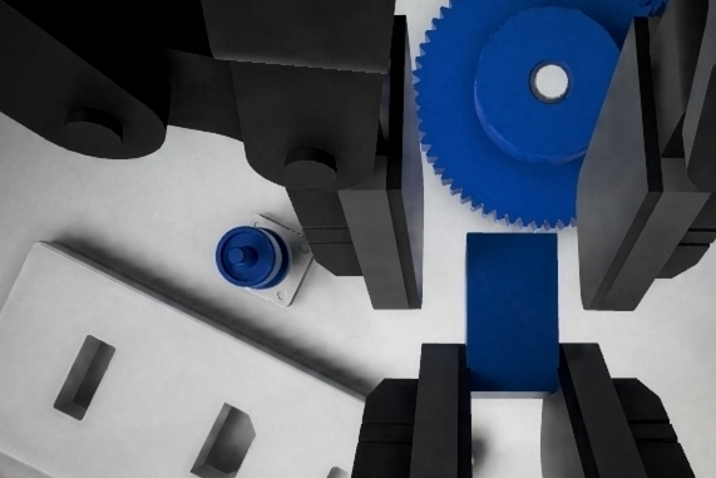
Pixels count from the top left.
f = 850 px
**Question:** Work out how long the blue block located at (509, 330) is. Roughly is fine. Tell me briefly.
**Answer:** 2 cm.

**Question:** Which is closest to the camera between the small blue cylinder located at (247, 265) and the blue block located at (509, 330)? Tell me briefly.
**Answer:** The nearer one is the blue block.

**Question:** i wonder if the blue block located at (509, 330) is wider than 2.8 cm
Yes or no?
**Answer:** No

